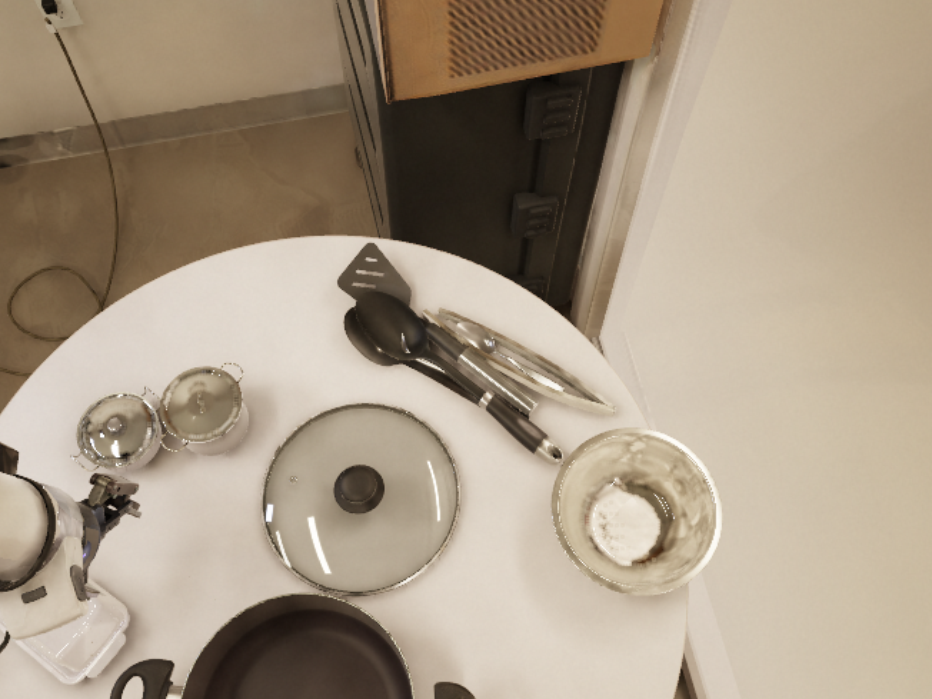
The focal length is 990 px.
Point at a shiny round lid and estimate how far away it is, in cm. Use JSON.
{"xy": [126, 438], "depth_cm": 121.5}
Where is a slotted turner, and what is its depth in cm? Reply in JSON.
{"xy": [502, 386], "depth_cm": 127.7}
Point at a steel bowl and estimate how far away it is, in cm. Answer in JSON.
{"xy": [633, 501], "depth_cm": 123.7}
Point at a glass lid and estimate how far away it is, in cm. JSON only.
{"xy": [383, 515], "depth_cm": 119.4}
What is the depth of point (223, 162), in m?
2.314
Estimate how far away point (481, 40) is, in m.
1.184
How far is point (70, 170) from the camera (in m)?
2.297
